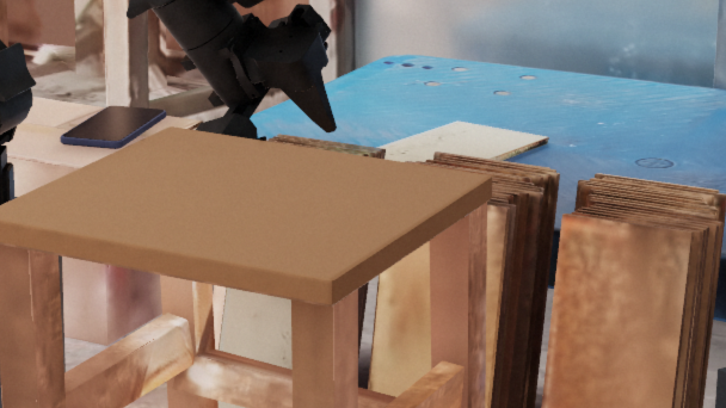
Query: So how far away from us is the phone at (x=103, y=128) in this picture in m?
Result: 2.2
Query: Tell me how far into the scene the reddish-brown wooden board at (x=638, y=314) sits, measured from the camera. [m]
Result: 1.7
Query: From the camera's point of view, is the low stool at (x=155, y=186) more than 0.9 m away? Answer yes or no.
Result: yes
